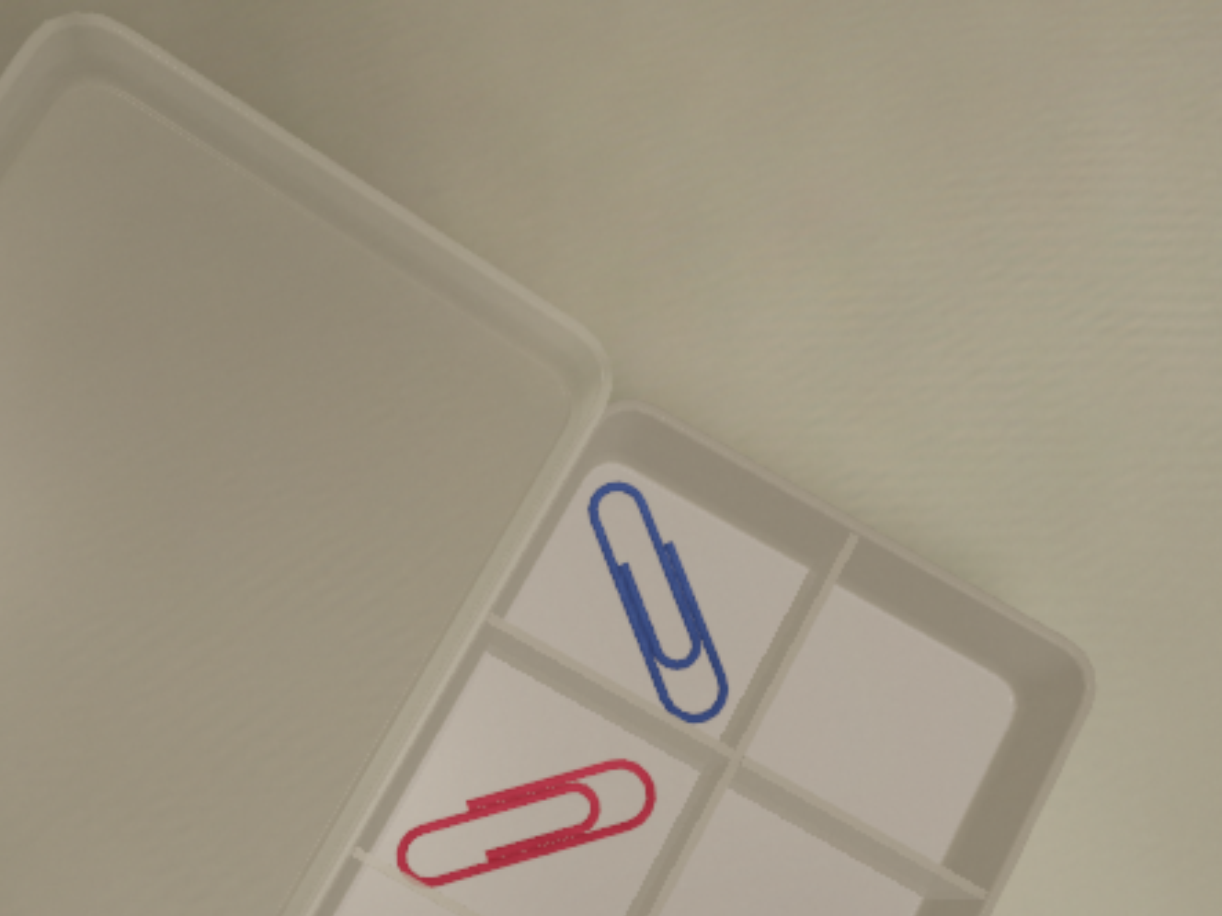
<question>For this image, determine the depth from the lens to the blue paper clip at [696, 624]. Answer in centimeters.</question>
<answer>around 15.9 cm</answer>
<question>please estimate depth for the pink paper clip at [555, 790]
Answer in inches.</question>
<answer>around 6.1 in</answer>
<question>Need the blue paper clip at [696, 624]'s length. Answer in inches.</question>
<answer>around 1.1 in</answer>
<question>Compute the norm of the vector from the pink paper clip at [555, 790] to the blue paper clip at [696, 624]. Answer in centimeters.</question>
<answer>around 2.3 cm</answer>
